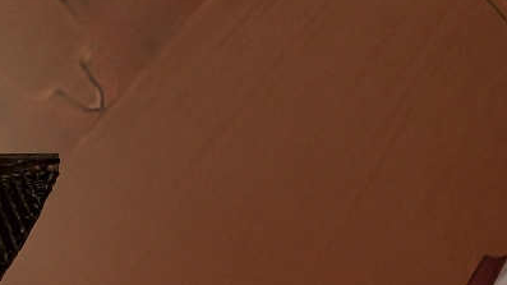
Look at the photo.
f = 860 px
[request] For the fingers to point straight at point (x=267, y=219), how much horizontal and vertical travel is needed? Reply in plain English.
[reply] Go 2.3 centimetres right and 6.2 centimetres down.
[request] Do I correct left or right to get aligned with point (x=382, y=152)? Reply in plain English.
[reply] Right.
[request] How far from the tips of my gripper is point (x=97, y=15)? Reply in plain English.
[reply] Around 13.8 centimetres to point (x=97, y=15).
